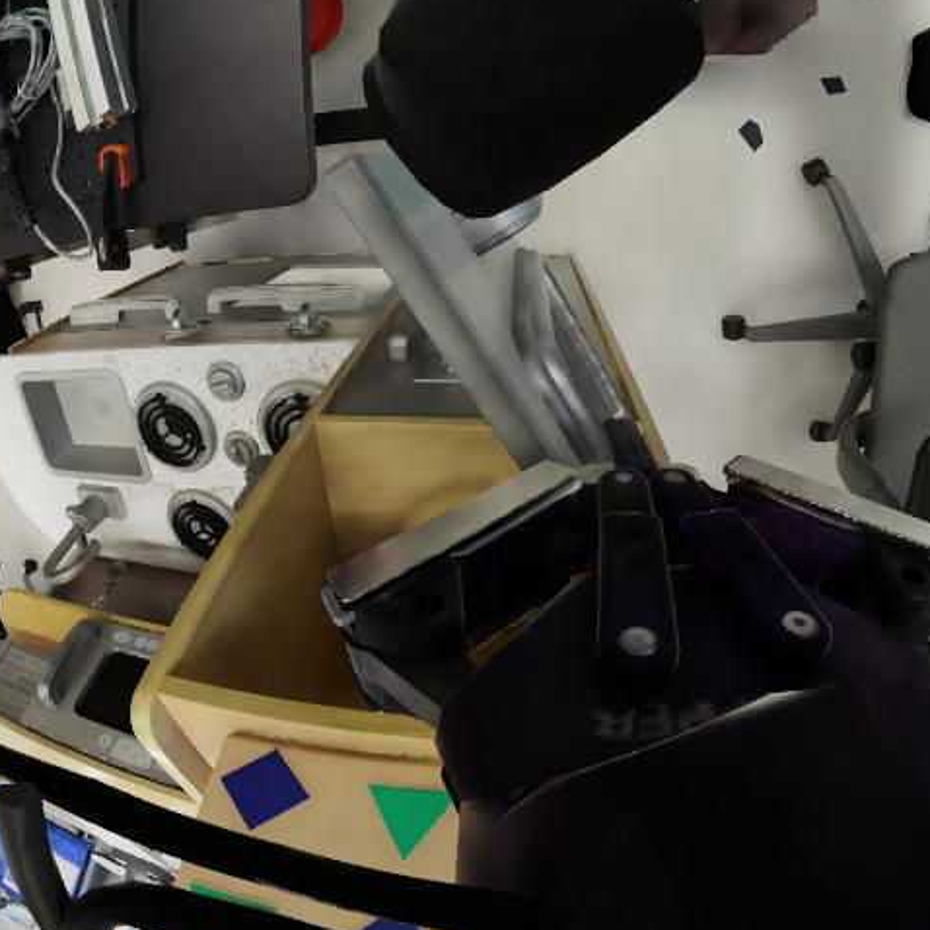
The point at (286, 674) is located 31.4 centimetres from the end effector's fingertips.
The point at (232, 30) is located 41.7 centimetres from the end effector's fingertips.
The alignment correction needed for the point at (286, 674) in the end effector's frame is 19.7 centimetres to the left and 22.9 centimetres down.
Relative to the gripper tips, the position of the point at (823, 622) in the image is lower.
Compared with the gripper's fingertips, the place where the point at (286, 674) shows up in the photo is lower.
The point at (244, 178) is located 36.8 centimetres from the end effector's fingertips.
